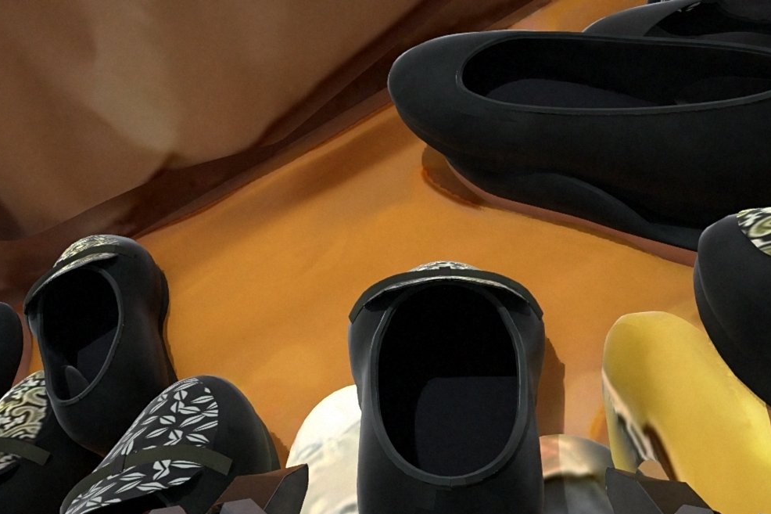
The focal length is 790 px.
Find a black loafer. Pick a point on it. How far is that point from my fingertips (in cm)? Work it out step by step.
Where the fingertips would meet: at (456, 469), depth ≈ 23.3 cm
Black loafer: at (84, 319), depth ≈ 55.1 cm
Ahead = object depth - fingertip depth = 55.1 - 23.3 = 31.8 cm
Right of the fingertips ≈ -24.3 cm
Down from the fingertips ≈ -4.2 cm
Total distance = sqrt(ahead^2 + right^2 + down^2) = sqrt(31.8^2 + (-24.3)^2 + (-4.2)^2) = 40.2 cm
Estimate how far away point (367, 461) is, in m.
0.239
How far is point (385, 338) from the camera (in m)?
0.388
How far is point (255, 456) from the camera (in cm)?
33.1
